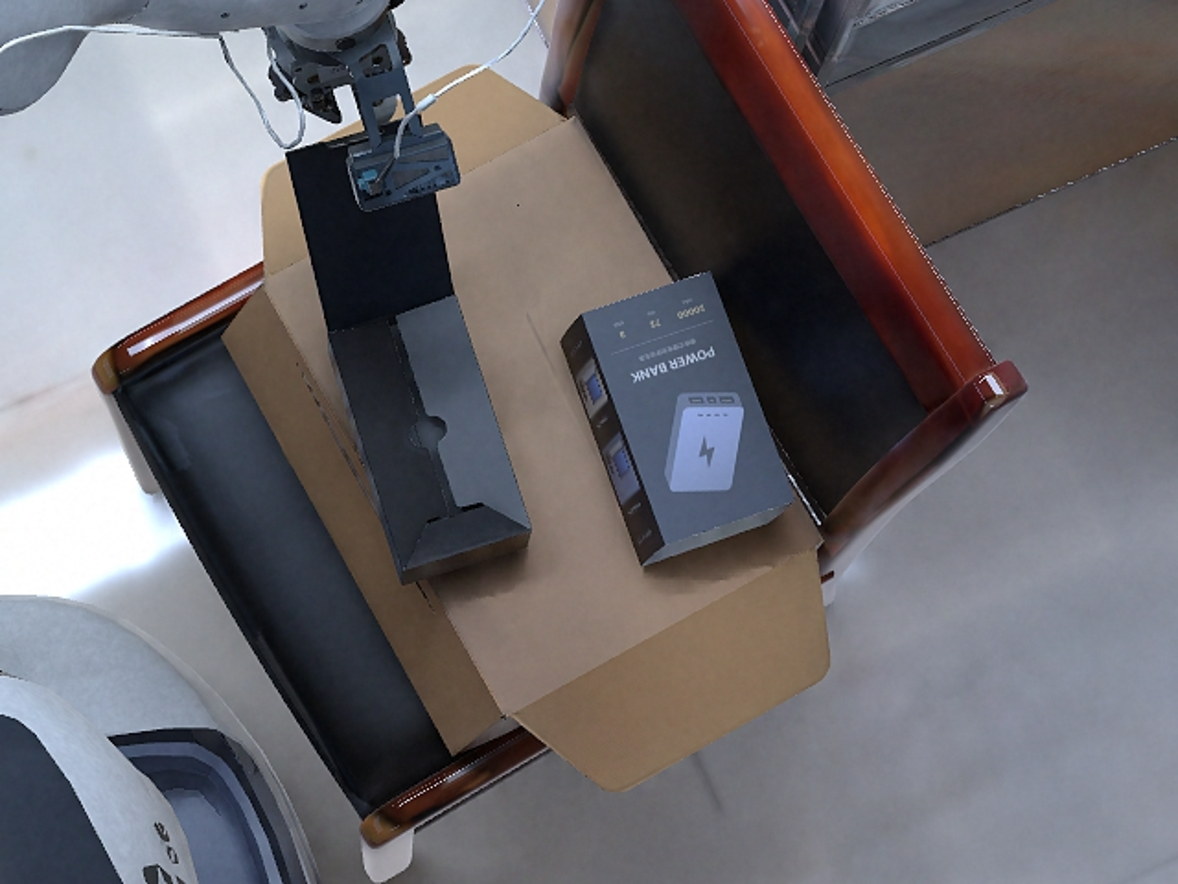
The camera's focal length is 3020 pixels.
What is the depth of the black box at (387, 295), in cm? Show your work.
True size ≈ 31.5 cm
Opposite edges: (342, 136), (465, 565)
Apparent size = √((465 - 342)² + (565 - 136)²) = 446 px
Depth = focal length · true size / apparent size = 3020 · 31.5 / 446 = 213.3 cm
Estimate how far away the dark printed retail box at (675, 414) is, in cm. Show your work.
True size ≈ 19.0 cm
Opposite edges: (632, 296), (720, 539)
Apparent size = √((720 - 632)² + (539 - 296)²) = 258 px
Depth = focal length · true size / apparent size = 3020 · 19.0 / 258 = 222.4 cm
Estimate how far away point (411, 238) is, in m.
2.091
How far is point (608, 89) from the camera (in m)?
2.175
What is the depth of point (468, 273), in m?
2.220
